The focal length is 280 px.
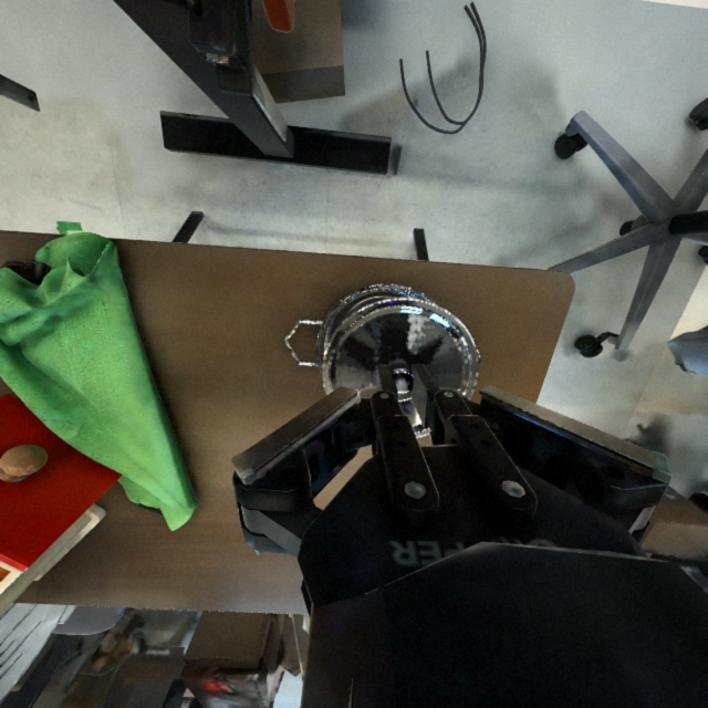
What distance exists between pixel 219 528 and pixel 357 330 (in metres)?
0.292

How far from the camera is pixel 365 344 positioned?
172 mm

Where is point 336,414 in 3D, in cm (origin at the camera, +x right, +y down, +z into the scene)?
(-0.7, 2.4, 11.0)

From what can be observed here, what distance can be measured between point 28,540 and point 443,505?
0.291 metres

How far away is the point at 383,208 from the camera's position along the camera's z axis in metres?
0.834

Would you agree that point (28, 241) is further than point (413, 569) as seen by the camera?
Yes

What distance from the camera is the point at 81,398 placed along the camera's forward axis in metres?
0.239

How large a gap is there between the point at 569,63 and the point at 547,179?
0.853 ft

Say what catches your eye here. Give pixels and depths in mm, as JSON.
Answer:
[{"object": "grey office chair", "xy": [660, 221], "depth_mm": 687}, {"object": "green cloth", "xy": [112, 414], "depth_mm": 241}]

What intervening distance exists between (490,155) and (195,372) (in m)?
0.952

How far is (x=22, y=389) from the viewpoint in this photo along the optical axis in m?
0.216

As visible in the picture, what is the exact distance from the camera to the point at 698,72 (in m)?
0.727

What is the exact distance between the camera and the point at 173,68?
2.365 feet

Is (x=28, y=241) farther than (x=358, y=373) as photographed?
Yes

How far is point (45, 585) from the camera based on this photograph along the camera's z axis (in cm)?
34.5

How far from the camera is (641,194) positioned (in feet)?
2.231

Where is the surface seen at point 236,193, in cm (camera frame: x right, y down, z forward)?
(-34.6, -47.3, 81.9)
